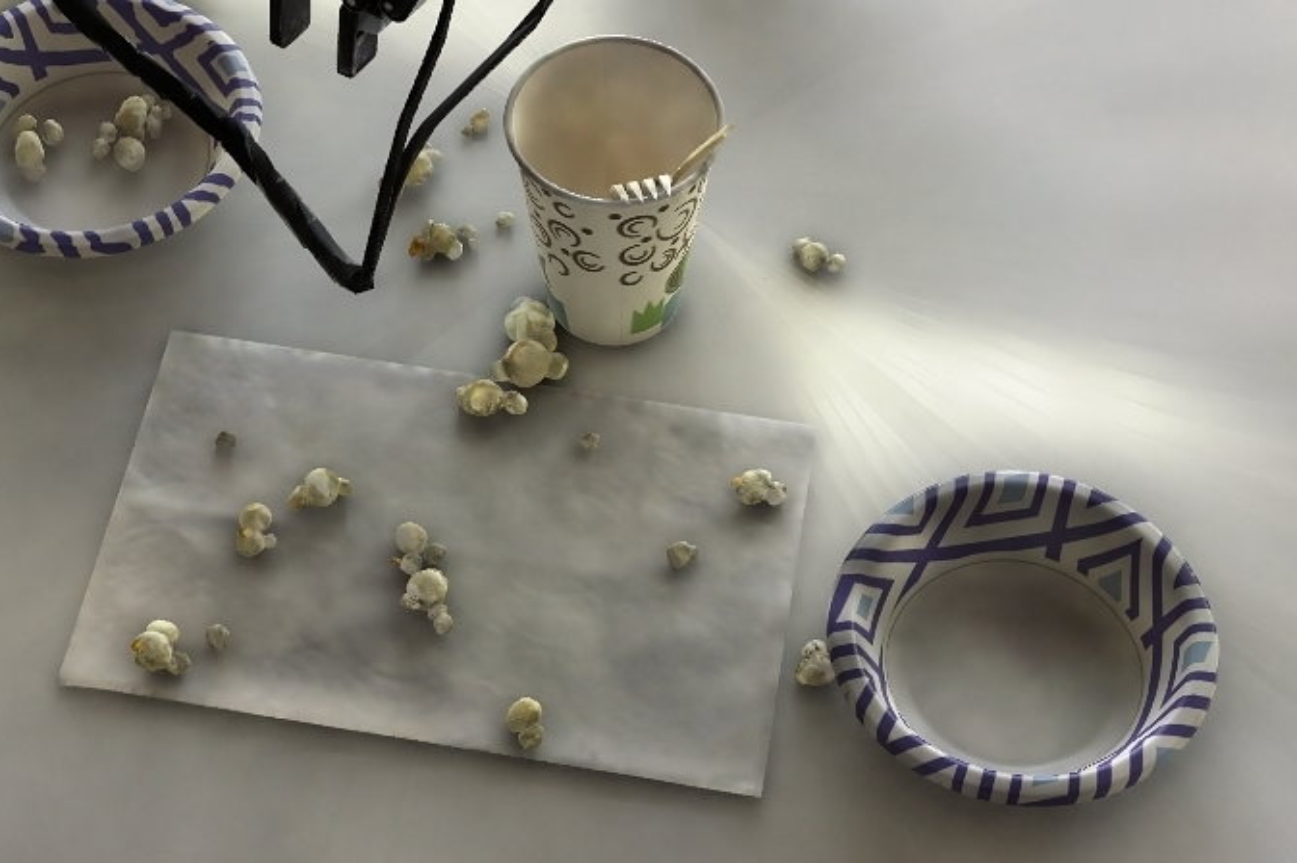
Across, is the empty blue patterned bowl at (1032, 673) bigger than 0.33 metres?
no
